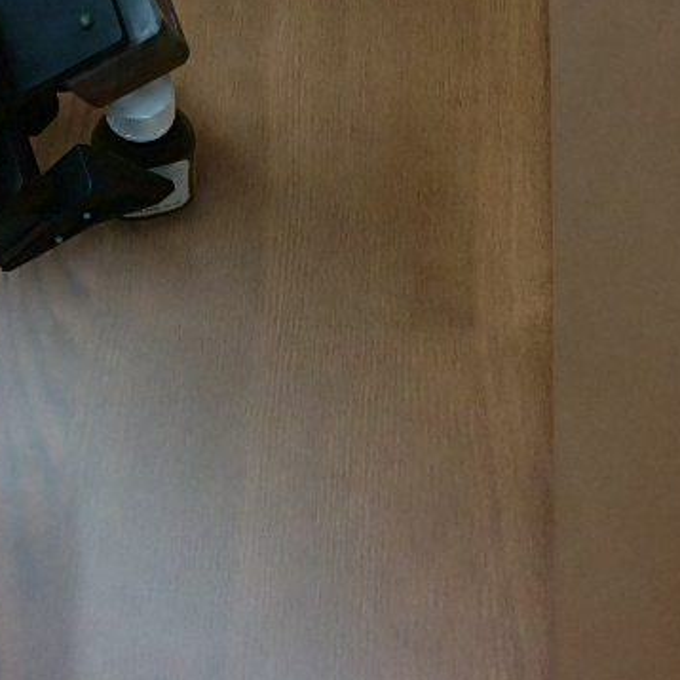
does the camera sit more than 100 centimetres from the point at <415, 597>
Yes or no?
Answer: no
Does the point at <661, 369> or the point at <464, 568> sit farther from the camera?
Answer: the point at <464, 568>
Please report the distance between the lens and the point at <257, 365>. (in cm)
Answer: 41.4 centimetres
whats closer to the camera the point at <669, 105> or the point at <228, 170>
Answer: the point at <669, 105>
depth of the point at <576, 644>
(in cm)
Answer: 38.7 centimetres
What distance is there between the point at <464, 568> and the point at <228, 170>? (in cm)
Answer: 24.3 centimetres
